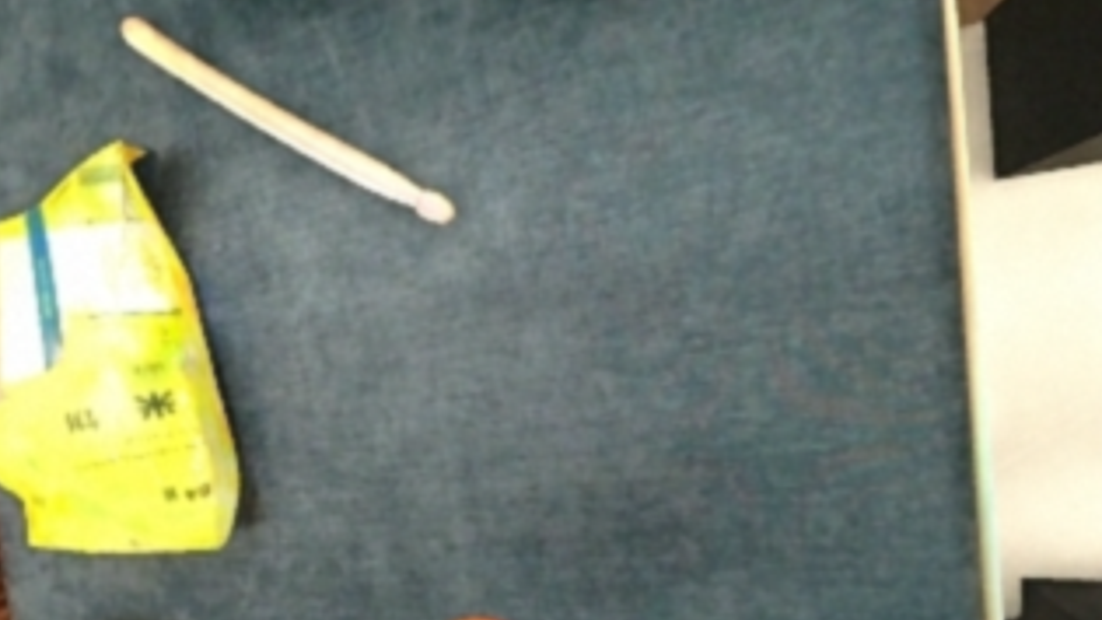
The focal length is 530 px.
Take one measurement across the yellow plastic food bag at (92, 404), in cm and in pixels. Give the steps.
Real span ≈ 22.3 cm
Edge pixels: (39, 203), (132, 552)
Span in the image = √((132 − 39)² + (552 − 203)²) = 361 px
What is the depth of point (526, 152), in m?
0.252
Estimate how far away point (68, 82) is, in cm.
35.0
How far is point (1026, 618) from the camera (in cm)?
48.4
